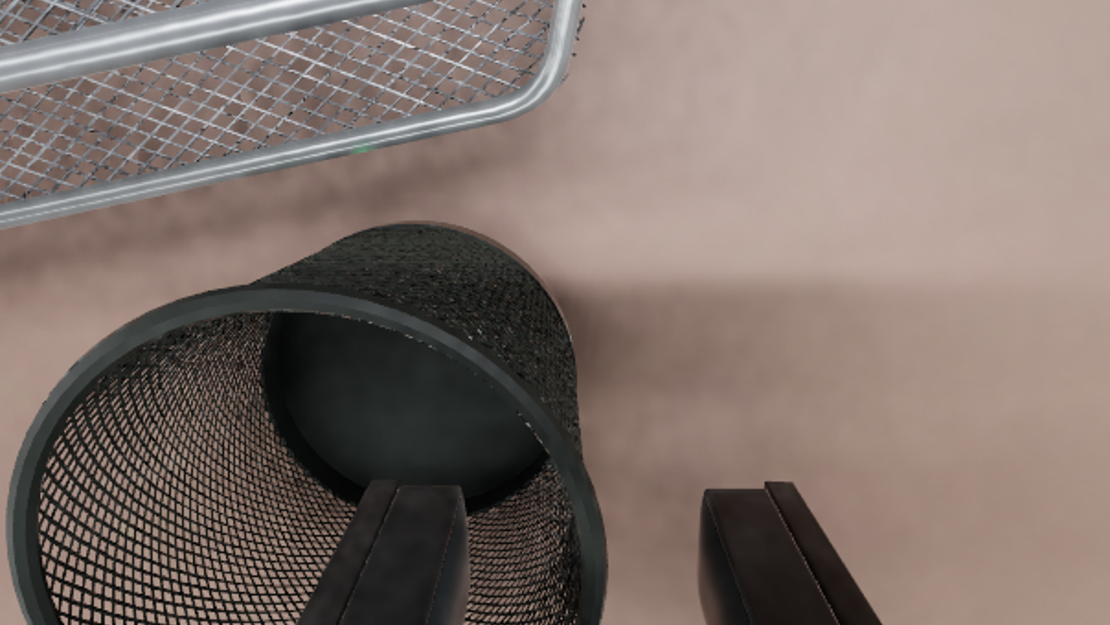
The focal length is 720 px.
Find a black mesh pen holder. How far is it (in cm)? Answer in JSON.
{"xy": [392, 324], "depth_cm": 9.8}
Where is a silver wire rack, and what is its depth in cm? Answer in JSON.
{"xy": [89, 48], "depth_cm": 8.1}
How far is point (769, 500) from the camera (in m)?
0.116
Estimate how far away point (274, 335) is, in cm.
19.3
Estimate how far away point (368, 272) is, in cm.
12.0
